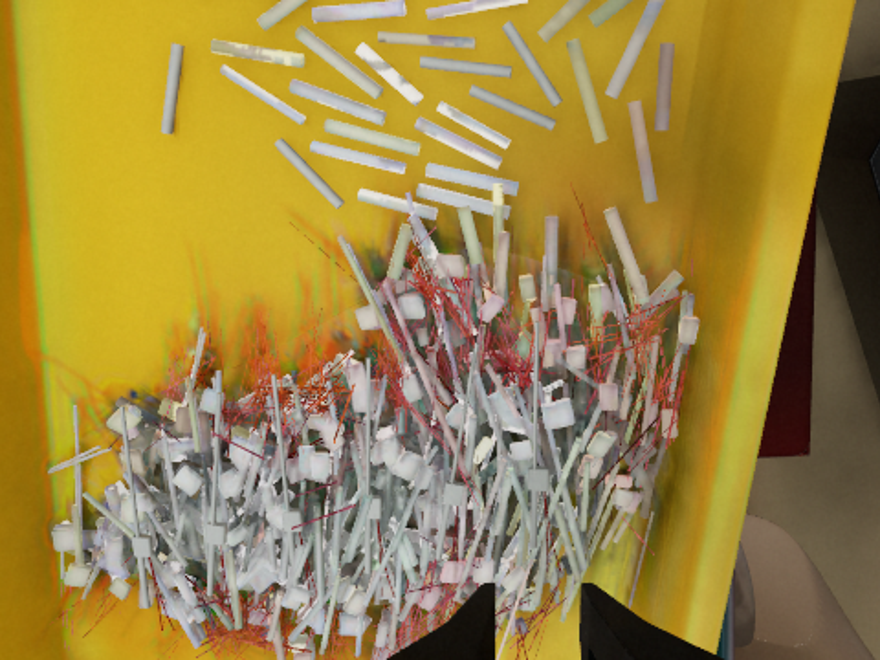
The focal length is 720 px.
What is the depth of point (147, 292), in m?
0.245
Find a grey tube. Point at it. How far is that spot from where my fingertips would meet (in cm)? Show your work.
Where the fingertips would meet: at (537, 610), depth ≈ 15.9 cm
Grey tube: at (175, 83), depth ≈ 22.2 cm
Forward = object depth - fingertip depth = 22.2 - 15.9 = 6.3 cm
Right of the fingertips ≈ -10.8 cm
Down from the fingertips ≈ -13.7 cm
Straight-line distance = √(forward² + right² + down²) = √(6.3² + (-10.8)² + (-13.7)²) = 18.5 cm
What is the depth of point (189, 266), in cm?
24.1
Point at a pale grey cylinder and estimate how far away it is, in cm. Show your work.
Pixel: (374, 116)
Edge pixels: (289, 84), (384, 119)
Size in pixels = √((384 - 289)² + (119 - 84)²) = 101 px
Real size ≈ 3.1 cm
Depth = focal length × real size / size in pixels = 720 × 3.1 / 101 = 22.1 cm
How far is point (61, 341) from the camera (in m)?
0.253
